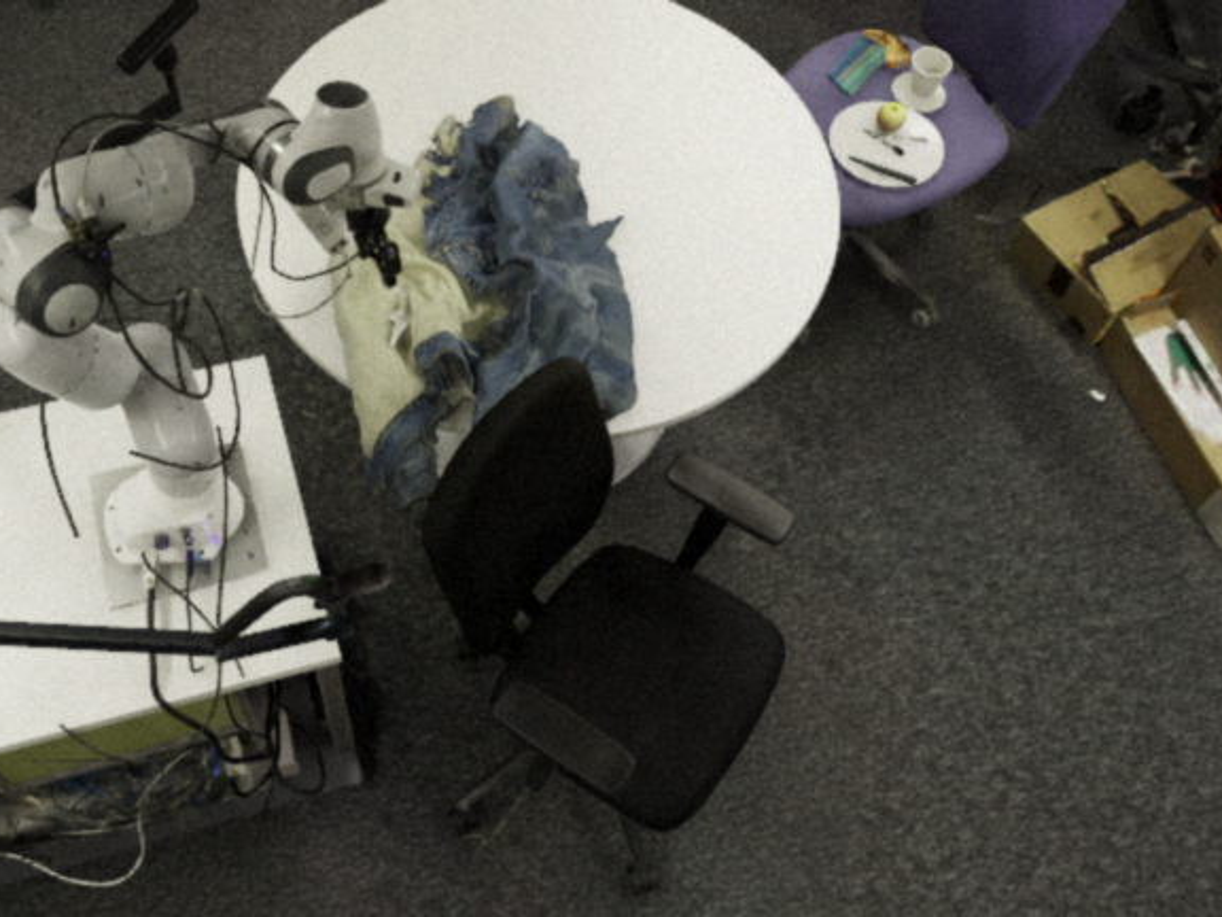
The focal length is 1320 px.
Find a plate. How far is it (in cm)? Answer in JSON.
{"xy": [915, 166], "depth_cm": 295.5}
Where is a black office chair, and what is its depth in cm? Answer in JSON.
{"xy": [639, 712], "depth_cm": 237.8}
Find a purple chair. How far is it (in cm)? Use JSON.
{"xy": [1002, 39], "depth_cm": 298.6}
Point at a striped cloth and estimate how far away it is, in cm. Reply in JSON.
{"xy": [868, 56], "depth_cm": 311.8}
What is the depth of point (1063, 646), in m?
3.000
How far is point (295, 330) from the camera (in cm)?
244.9
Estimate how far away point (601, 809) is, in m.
2.764
